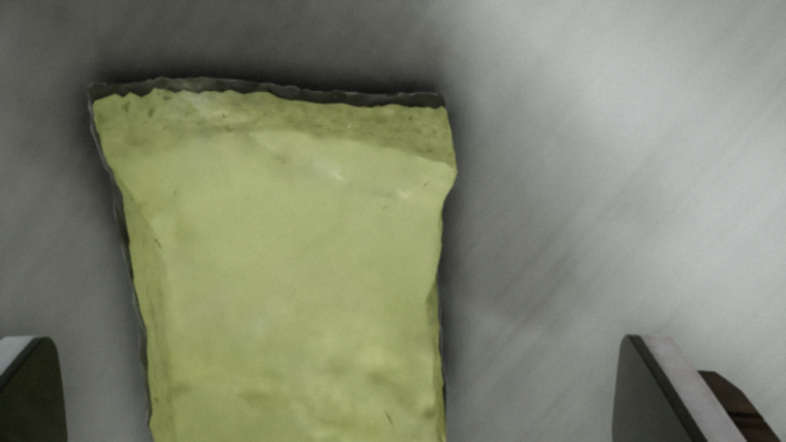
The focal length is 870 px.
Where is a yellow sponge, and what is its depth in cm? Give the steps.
Location: (236, 271)
Edges: (124, 259), (439, 259)
Size in pixels = 439 − 124 = 315 px
Real size ≈ 5.2 cm
Distance = focal length × real size / size in pixels = 870 × 5.2 / 315 = 14.4 cm
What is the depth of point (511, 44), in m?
0.142
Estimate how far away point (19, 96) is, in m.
0.144
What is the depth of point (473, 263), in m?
0.155
